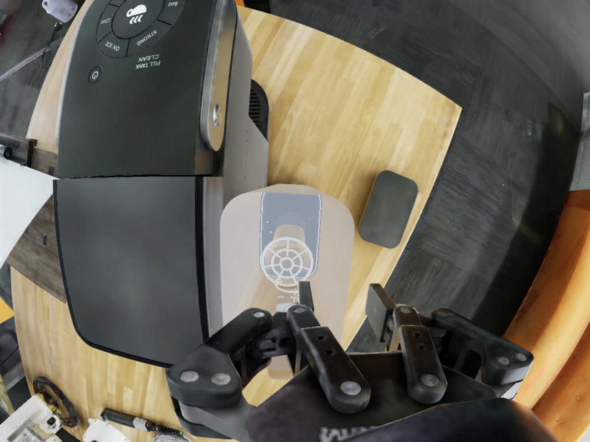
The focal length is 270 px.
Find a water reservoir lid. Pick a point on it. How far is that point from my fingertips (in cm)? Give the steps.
Where the fingertips would meet: pixel (338, 296), depth ≈ 16.7 cm
Water reservoir lid: pixel (388, 204), depth ≈ 41.2 cm
Ahead = object depth − fingertip depth = 41.2 − 16.7 = 24.5 cm
Right of the fingertips ≈ 12.1 cm
Down from the fingertips ≈ -7.6 cm
Distance = √(ahead² + right² + down²) = √(24.5² + 12.1² + (-7.6)²) = 28.4 cm
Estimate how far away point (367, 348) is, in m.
1.30
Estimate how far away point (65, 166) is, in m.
0.13
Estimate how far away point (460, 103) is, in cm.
110.0
